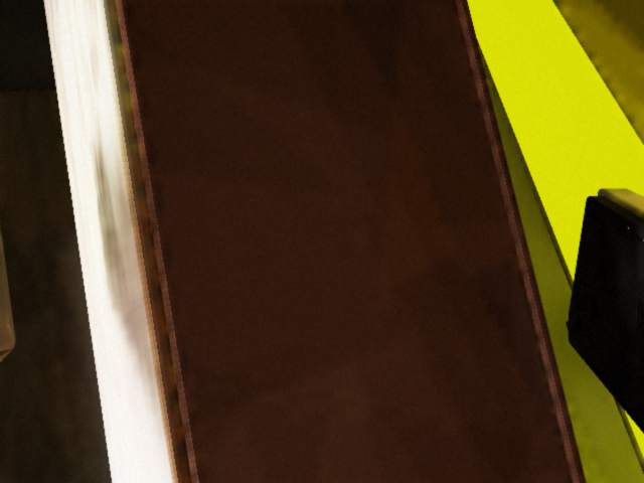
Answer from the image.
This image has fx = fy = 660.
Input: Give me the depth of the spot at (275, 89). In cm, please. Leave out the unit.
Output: 6.3
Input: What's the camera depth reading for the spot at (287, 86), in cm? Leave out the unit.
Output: 6.4
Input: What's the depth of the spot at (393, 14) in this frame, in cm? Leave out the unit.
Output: 7.0
